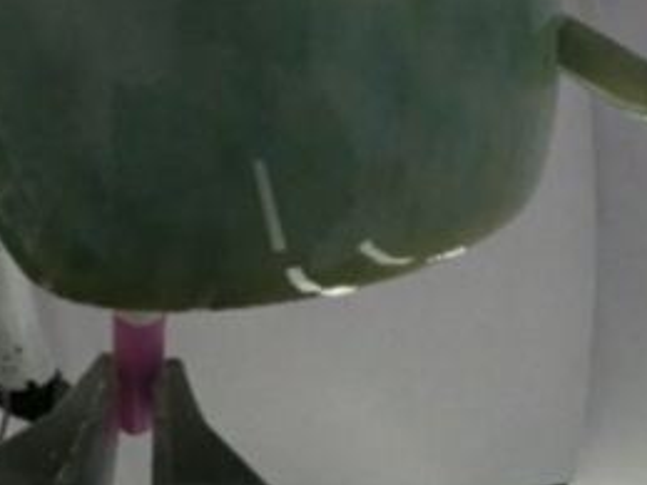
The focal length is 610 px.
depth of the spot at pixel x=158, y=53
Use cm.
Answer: Around 5.1 centimeters.
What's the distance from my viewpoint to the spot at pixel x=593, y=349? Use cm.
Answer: Around 101.8 centimeters.
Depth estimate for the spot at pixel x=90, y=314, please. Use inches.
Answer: Around 39.5 inches.
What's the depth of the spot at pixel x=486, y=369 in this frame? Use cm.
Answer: Around 104.0 centimeters.
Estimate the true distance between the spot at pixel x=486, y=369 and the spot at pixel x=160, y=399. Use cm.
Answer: Around 100.1 centimeters.
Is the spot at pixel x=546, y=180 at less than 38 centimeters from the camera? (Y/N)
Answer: N.
